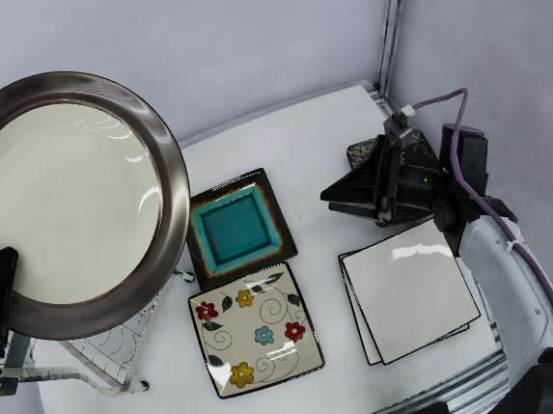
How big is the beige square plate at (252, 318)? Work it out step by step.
Real span ≈ 21.6 cm
Edge pixels: (201, 351), (308, 312)
Apparent span = √((308 - 201)² + (351 - 312)²) = 114 px
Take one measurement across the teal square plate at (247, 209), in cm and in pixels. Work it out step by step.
Real span ≈ 20.4 cm
Edge pixels: (188, 247), (280, 210)
Apparent span = √((280 - 188)² + (247 - 210)²) = 99 px
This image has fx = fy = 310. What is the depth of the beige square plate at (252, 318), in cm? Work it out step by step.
Depth = focal length × real span / apparent span = 310 × 21.6 / 114 = 58.7 cm
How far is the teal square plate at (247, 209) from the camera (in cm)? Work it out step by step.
Depth = focal length × real span / apparent span = 310 × 20.4 / 99 = 63.9 cm
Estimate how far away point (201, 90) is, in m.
0.60
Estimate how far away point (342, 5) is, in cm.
45.5
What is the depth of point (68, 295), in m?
0.22
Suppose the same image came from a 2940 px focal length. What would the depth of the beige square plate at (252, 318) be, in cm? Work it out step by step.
Depth = focal length × real span / apparent span = 2940 × 21.6 / 114 = 557.1 cm
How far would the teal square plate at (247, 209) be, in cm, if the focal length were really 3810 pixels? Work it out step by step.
Depth = focal length × real span / apparent span = 3810 × 20.4 / 99 = 785.1 cm
